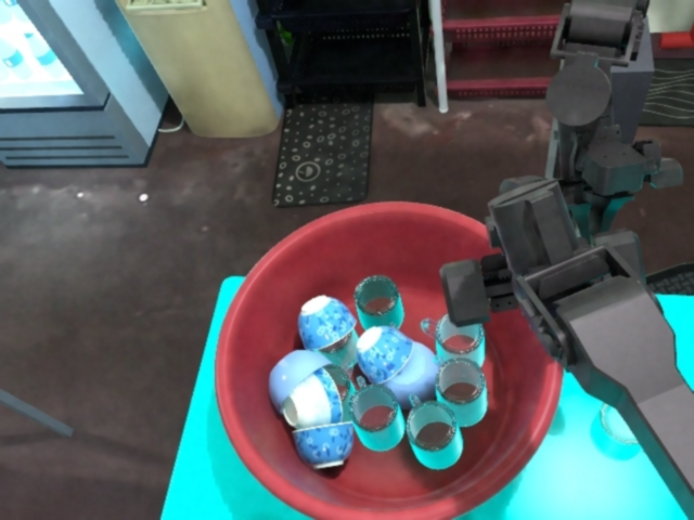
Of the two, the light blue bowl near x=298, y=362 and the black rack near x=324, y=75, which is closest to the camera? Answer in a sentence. From the camera's viewpoint, the closer of the light blue bowl near x=298, y=362 and the black rack near x=324, y=75 is the light blue bowl.
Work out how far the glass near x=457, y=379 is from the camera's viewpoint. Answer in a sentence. The glass near x=457, y=379 sits 82 cm from the camera.
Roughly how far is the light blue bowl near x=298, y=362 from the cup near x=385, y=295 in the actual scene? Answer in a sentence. The light blue bowl near x=298, y=362 and the cup near x=385, y=295 sit about 15 cm from each other.
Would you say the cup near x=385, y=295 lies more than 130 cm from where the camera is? no
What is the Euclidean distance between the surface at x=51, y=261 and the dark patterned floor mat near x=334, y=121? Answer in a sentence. Measured in 3D, the distance from the surface at x=51, y=261 to the dark patterned floor mat near x=334, y=121 is 98 cm.
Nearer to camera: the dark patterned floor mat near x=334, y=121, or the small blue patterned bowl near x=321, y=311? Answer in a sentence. In this photo, of the dark patterned floor mat near x=334, y=121 and the small blue patterned bowl near x=321, y=311, the one closer to the camera is the small blue patterned bowl.
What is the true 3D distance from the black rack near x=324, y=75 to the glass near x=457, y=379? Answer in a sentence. As the crow flies, the black rack near x=324, y=75 to the glass near x=457, y=379 is 155 cm.
